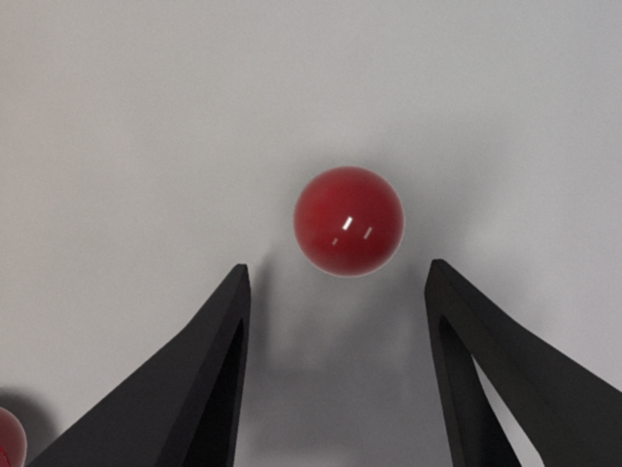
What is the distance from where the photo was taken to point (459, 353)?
10.5cm

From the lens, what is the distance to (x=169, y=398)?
0.066m

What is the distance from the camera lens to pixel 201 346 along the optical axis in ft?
0.260

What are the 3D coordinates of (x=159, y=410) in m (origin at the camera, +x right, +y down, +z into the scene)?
(-0.023, 0.027, 0.064)

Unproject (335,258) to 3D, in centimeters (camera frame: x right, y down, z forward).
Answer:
(0.7, 0.7, 11.9)

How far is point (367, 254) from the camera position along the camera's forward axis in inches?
4.64

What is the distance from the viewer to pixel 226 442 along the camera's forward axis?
0.324 ft

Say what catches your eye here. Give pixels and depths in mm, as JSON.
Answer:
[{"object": "red ball", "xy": [330, 232], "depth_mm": 116}]

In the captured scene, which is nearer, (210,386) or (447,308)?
(210,386)

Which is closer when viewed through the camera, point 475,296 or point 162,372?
point 162,372

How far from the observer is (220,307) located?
9.3 centimetres

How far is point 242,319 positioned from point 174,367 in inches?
1.46

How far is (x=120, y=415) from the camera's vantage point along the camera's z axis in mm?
63

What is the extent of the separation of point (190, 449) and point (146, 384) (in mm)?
38

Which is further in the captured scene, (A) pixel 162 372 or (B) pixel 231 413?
(B) pixel 231 413

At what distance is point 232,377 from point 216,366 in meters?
0.023

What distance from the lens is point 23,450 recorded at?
0.138 metres

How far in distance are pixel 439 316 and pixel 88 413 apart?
0.081 m
